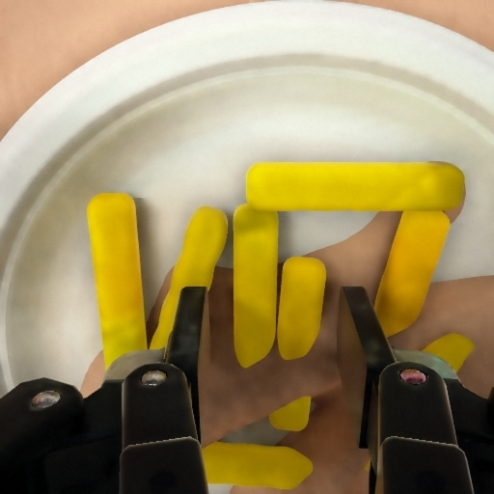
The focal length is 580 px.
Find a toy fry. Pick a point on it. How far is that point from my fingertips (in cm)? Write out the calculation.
Where the fingertips would meet: at (272, 317), depth ~ 15.4 cm
Toy fry: at (410, 239), depth ~ 14.5 cm
Ahead = object depth - fingertip depth = 14.5 - 15.4 = -0.9 cm
Right of the fingertips ~ 3.4 cm
Down from the fingertips ~ -2.0 cm
Straight-line distance = sqrt(ahead**2 + right**2 + down**2) = sqrt((-0.9)**2 + 3.4**2 + (-2.0)**2) = 4.0 cm
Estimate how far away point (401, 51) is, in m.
0.123
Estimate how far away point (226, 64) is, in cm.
12.4
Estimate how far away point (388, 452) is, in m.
0.084
